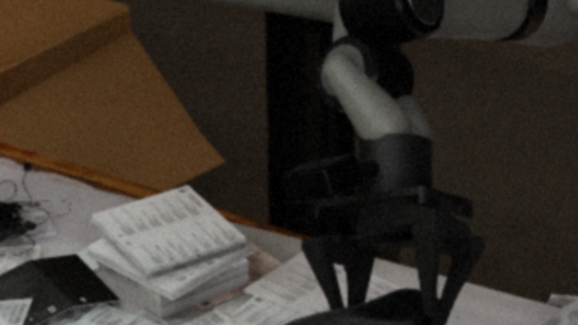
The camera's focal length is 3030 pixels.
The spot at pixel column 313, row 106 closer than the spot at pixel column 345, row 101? no
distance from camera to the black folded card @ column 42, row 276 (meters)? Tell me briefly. The depth of the black folded card @ column 42, row 276 is 2.47 m.
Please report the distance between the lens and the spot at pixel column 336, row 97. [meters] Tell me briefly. The z-distance from the camera to the spot at pixel column 336, row 97 is 2.25 m.
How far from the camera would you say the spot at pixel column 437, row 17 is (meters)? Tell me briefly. The spot at pixel column 437, row 17 has a depth from the camera of 2.26 m.
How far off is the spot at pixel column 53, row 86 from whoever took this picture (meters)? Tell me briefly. Along the camera's viewing axis, the spot at pixel column 53, row 86 is 3.21 m out.
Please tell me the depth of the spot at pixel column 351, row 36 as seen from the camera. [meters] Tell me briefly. The depth of the spot at pixel column 351, row 36 is 2.25 m.
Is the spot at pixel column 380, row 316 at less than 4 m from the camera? yes
